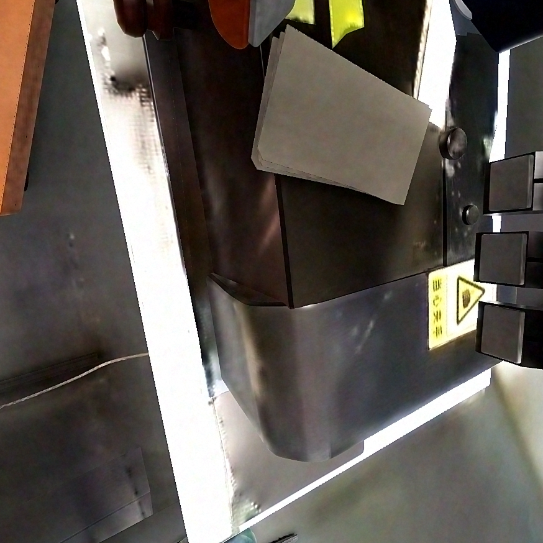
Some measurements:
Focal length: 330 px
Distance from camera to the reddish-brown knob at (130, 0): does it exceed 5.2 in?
yes
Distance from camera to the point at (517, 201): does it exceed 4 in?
yes
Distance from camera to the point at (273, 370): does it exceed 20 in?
no
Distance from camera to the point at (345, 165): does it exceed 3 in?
yes
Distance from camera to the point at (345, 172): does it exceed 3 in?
yes
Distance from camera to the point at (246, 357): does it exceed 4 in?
yes
